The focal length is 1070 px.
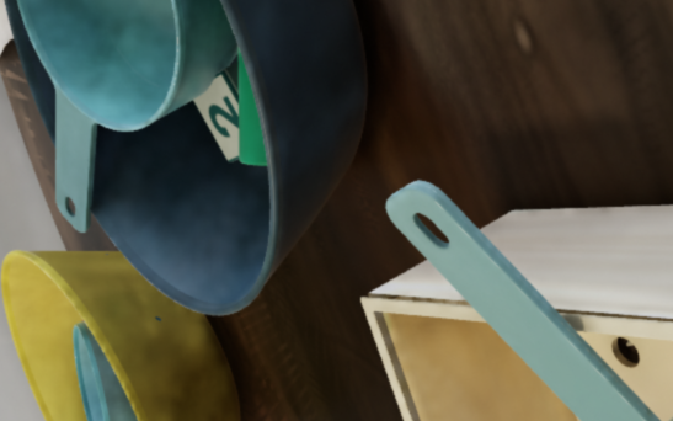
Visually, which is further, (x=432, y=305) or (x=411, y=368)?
(x=411, y=368)

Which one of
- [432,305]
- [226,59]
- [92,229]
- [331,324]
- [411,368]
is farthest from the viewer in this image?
[92,229]

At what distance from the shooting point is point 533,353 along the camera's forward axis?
0.786ft

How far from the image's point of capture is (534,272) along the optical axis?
0.264m

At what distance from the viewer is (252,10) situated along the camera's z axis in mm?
290

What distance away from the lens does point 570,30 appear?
0.281m

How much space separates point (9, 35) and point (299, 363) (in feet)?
0.803

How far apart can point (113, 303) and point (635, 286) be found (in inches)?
12.83

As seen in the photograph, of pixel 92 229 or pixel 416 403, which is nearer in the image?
pixel 416 403

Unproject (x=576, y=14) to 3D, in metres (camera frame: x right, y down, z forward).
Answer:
(0.062, -0.051, 0.277)

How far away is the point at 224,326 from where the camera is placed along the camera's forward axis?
0.537 meters

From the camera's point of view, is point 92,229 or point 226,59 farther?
point 92,229

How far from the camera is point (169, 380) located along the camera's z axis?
1.655 ft

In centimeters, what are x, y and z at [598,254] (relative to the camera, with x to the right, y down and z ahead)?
(6.3, 1.1, 26.0)

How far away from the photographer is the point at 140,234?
419 millimetres

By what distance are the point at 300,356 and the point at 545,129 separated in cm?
21.4

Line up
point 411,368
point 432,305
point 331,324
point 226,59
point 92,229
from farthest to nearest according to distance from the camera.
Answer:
point 92,229
point 331,324
point 226,59
point 411,368
point 432,305

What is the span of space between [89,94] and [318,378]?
0.167m

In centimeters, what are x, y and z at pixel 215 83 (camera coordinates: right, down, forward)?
(-4.1, -4.4, 36.7)

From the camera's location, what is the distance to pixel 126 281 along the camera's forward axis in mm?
527

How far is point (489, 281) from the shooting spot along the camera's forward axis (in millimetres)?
230

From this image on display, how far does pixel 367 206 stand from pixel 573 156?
10.8cm

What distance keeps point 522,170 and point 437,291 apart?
5.9 centimetres
